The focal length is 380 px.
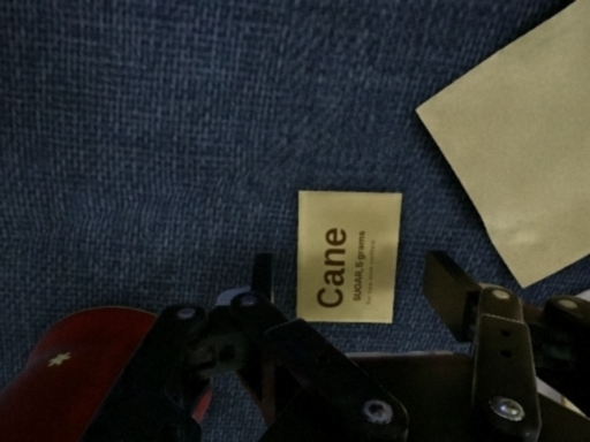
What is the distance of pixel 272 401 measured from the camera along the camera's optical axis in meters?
0.103

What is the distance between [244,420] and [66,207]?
146 mm

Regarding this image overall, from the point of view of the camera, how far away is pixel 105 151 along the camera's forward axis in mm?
161

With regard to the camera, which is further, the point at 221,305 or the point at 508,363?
the point at 221,305

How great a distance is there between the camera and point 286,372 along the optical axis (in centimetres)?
10.1

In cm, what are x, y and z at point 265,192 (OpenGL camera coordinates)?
(-1.3, 1.3, -17.1)

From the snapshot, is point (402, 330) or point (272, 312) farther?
point (402, 330)

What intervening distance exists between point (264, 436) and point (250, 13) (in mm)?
141

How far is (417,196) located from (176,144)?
0.108m

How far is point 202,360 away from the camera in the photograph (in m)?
0.117

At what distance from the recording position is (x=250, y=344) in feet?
0.393

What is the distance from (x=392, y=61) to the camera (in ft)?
0.507

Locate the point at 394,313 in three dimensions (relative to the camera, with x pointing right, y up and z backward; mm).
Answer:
(51, -47, -195)

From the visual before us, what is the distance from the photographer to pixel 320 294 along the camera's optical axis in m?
0.185

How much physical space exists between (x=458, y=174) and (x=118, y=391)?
14.7 centimetres

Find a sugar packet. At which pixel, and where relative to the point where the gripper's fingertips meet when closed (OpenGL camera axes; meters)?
(341, 248), offset (-0.002, 0.008, 0.000)

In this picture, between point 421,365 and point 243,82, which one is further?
point 243,82

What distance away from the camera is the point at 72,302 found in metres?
0.185
